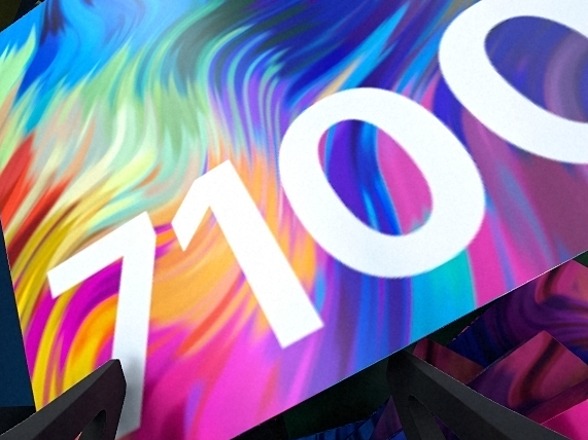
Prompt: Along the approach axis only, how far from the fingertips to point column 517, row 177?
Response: 1.2 cm

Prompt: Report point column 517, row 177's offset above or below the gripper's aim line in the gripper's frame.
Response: 6.2 cm up

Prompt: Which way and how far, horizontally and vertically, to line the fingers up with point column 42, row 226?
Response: 9.4 cm left, then 3.2 cm up

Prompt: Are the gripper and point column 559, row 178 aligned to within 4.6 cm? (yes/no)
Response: no

